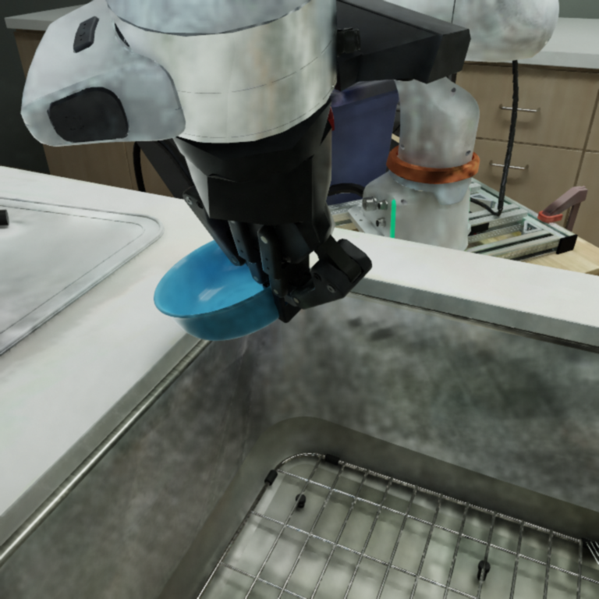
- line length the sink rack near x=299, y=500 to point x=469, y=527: 17.7 cm.
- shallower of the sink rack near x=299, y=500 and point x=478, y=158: The sink rack near x=299, y=500.
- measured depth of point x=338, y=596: 54.1 cm.
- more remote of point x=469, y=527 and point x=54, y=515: Point x=469, y=527.
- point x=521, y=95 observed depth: 157.1 cm.
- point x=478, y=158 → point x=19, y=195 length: 63.6 cm.
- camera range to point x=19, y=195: 73.1 cm.
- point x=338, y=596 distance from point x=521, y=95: 143.7 cm.
